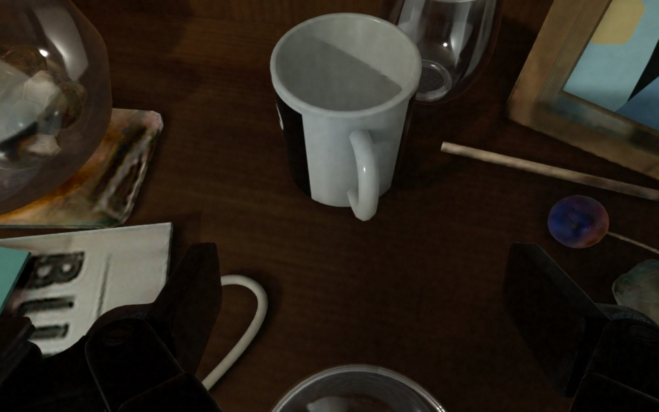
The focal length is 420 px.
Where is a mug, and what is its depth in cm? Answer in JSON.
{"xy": [356, 89], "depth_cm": 28.7}
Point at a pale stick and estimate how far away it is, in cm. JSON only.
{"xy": [565, 176], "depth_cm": 28.5}
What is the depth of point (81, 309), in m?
0.238
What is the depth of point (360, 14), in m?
0.242
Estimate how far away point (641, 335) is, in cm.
7.9
